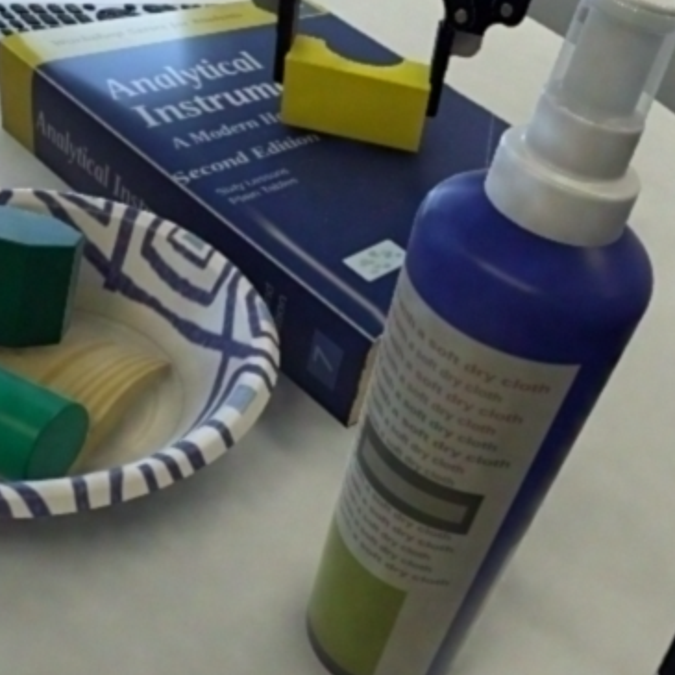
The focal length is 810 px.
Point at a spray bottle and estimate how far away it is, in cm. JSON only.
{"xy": [481, 470], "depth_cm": 16.6}
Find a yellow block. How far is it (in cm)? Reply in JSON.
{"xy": [352, 91], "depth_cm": 34.9}
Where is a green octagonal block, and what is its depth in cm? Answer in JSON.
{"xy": [13, 256], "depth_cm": 25.2}
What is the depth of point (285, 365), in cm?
31.7
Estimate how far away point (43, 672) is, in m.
0.211
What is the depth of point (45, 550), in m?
0.236
